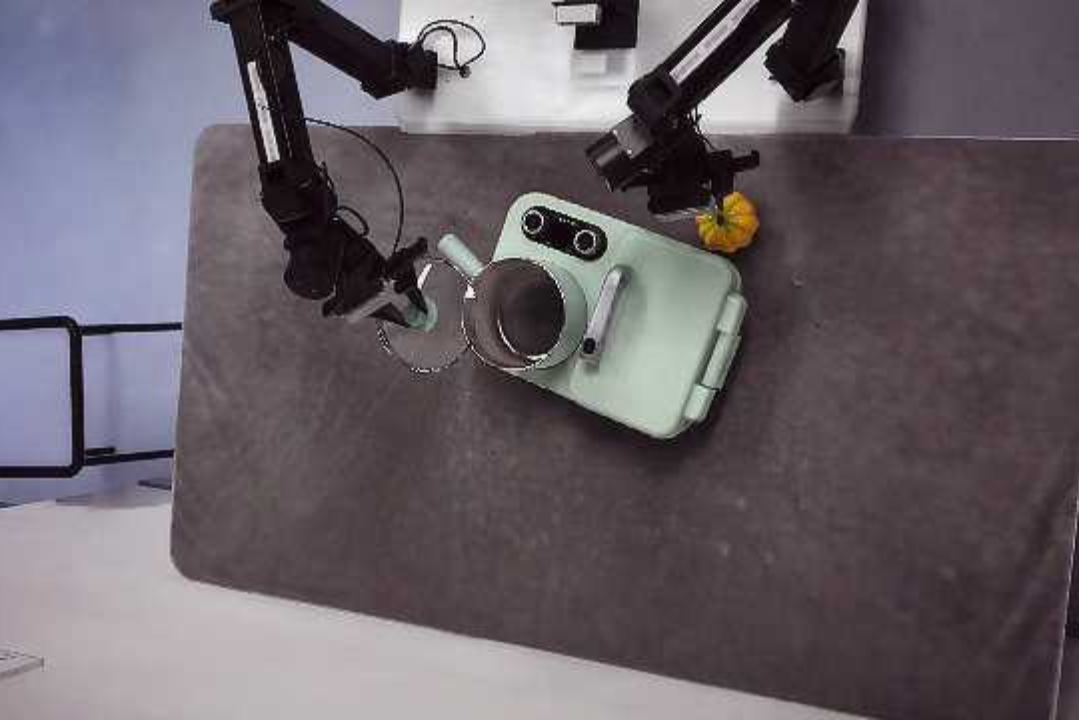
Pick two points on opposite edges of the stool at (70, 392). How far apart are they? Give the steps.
Physical size ~ 33.8 cm
Opposite edges: (70, 318), (70, 478)
Size in pixels = 478 - 318 = 160 px
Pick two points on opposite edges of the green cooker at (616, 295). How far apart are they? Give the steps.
Physical size ~ 25.6 cm
Opposite edges: (578, 403), (641, 228)
Size in pixels = sqrt((641 - 578)**2 + (403 - 228)**2) = 186 px
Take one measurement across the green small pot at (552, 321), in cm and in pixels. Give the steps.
Physical size ~ 15.8 cm
Opposite edges: (489, 365), (520, 256)
Size in pixels = sqrt((520 - 489)**2 + (365 - 256)**2) = 113 px
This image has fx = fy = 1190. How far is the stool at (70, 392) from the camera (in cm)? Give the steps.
Depth = focal length * physical size / size in pixels = 1190 * 33.8 / 160 = 251.4 cm
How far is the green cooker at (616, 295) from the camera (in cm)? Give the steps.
Depth = focal length * physical size / size in pixels = 1190 * 25.6 / 186 = 163.8 cm
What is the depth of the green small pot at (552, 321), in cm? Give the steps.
Depth = focal length * physical size / size in pixels = 1190 * 15.8 / 113 = 166.4 cm
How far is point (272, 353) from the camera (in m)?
1.968
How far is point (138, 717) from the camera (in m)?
1.421
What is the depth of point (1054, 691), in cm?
150.3
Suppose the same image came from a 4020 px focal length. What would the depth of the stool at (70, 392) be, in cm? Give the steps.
Depth = focal length * physical size / size in pixels = 4020 * 33.8 / 160 = 849.2 cm
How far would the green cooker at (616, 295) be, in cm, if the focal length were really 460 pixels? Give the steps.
Depth = focal length * physical size / size in pixels = 460 * 25.6 / 186 = 63.3 cm
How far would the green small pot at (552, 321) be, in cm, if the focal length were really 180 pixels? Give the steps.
Depth = focal length * physical size / size in pixels = 180 * 15.8 / 113 = 25.2 cm
